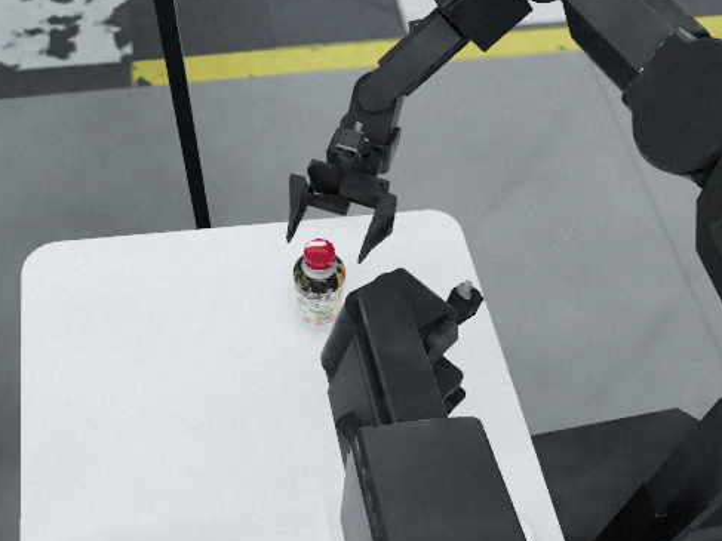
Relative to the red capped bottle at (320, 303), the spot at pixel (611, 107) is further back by 4.5 ft.
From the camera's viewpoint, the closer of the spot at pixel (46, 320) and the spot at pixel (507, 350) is the spot at pixel (46, 320).
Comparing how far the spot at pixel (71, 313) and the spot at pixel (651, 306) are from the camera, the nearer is the spot at pixel (71, 313).
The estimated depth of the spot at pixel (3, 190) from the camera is 7.3 ft.
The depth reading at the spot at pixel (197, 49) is 8.3 ft.
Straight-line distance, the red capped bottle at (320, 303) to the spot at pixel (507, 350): 3.3 ft.
